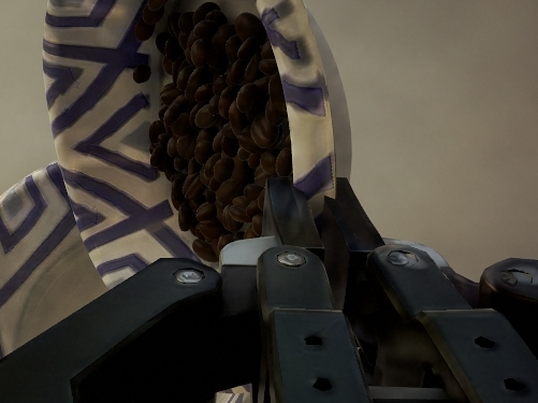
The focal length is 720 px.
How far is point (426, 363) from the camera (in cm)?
10.2
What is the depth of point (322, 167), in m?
0.153
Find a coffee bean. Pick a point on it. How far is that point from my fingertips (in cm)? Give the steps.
Where the fingertips would meet: pixel (299, 217), depth ~ 17.1 cm
Coffee bean: pixel (253, 141), depth ~ 21.5 cm
Forward = object depth - fingertip depth = 21.5 - 17.1 = 4.4 cm
Right of the fingertips ~ -0.7 cm
Down from the fingertips ~ -2.4 cm
Total distance = sqrt(forward**2 + right**2 + down**2) = sqrt(4.4**2 + (-0.7)**2 + (-2.4)**2) = 5.1 cm
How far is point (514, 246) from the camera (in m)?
0.276
